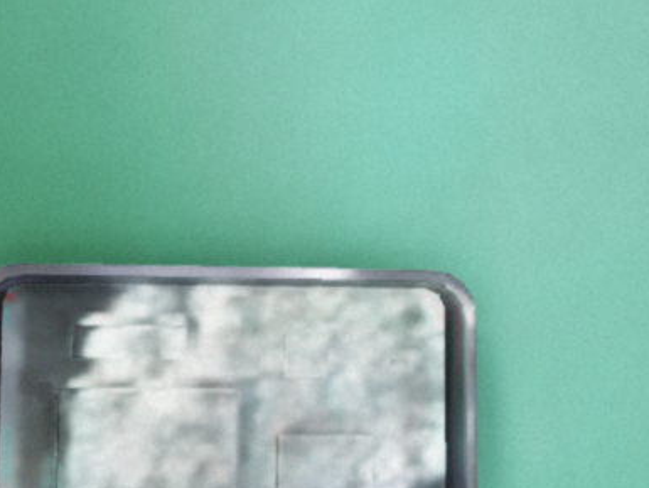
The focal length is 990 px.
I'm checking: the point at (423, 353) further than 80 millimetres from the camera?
yes

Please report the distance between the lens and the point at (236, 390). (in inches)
Maybe 5.9 inches.

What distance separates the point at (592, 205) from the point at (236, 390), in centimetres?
Roughly 7.3 centimetres in a straight line.

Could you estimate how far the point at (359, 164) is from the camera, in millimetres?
The point at (359, 164) sits about 172 millimetres away.

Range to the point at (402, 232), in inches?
6.7 inches from the camera.

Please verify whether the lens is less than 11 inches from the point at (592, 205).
yes

